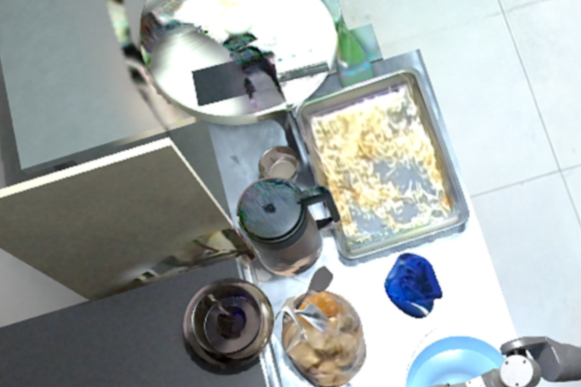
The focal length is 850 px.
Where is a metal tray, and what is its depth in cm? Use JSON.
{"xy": [372, 140], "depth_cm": 195.2}
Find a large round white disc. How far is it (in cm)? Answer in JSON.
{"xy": [177, 9], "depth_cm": 203.8}
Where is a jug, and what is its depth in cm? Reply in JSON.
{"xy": [267, 202], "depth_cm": 169.1}
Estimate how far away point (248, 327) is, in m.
1.784
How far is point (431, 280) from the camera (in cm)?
184.6
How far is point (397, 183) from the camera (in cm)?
192.1
